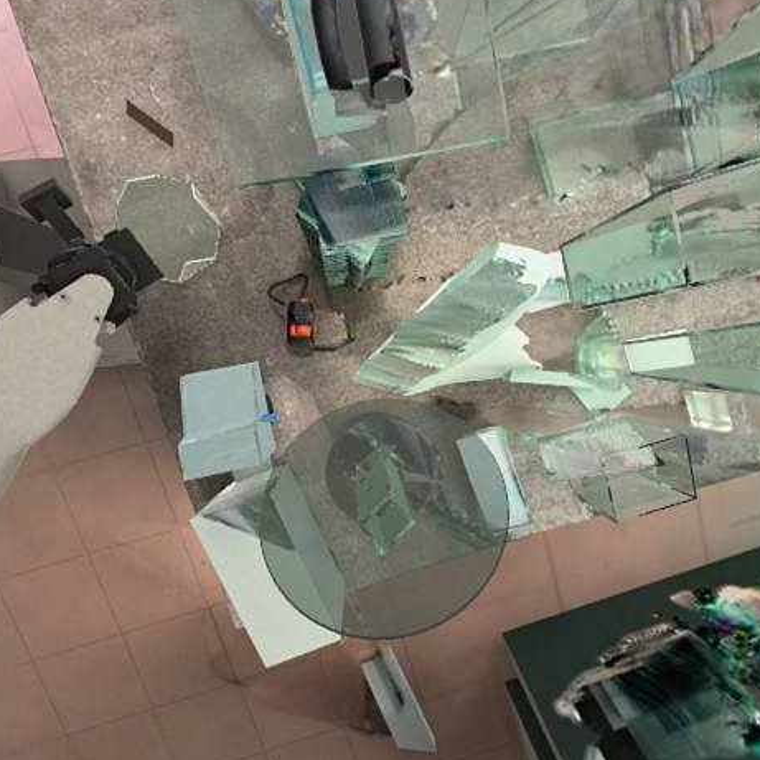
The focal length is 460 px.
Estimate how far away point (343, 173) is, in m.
0.483
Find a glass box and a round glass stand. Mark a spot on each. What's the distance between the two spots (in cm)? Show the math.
Glass box: at (708, 246), depth: about 70.0 cm
Round glass stand: at (434, 534), depth: about 52.6 cm
Difference across the image: about 58.6 cm
Depth difference = 70.0 - 52.6 = 17.4 cm
Distance = sqrt(difference across the image^2 + depth difference^2) = sqrt(58.6^2 + 17.4^2) = 61.1 cm
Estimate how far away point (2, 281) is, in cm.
98.8
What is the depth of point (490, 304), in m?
0.448
